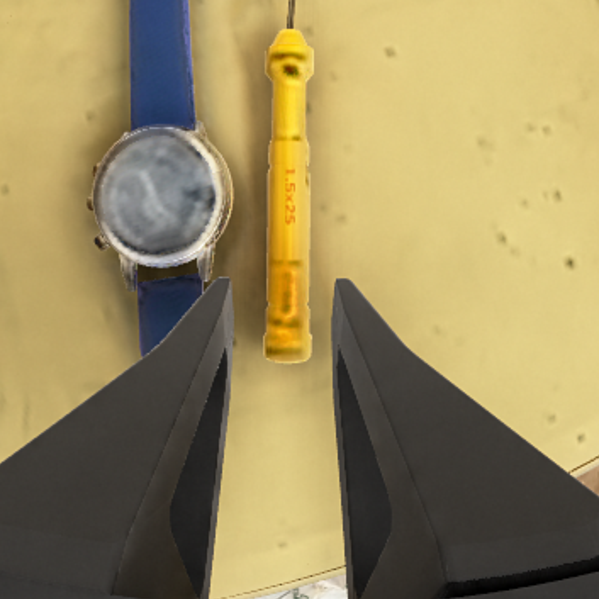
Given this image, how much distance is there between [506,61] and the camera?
5.20 inches

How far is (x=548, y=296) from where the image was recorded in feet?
0.463

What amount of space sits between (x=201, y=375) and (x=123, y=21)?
0.101 metres

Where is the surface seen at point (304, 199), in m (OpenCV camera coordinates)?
(0.001, -0.023, 0.126)

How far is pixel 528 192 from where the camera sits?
137 mm

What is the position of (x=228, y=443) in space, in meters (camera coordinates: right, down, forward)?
(-0.018, 0.038, 0.144)

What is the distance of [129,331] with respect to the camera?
0.455 ft

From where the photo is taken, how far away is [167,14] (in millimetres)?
124

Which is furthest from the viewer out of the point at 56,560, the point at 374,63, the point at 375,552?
the point at 374,63

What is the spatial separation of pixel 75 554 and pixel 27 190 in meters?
0.115

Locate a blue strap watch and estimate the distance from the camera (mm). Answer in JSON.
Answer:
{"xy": [187, 179], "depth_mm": 124}

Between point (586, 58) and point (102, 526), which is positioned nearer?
point (102, 526)

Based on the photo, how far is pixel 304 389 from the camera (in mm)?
142

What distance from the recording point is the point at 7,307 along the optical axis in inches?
5.39

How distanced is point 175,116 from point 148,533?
0.102 metres

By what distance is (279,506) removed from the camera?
0.147 meters

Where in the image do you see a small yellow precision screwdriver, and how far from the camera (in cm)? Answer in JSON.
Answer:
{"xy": [282, 63], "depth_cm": 12.0}

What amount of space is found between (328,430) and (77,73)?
11.4cm

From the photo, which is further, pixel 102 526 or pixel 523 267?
pixel 523 267
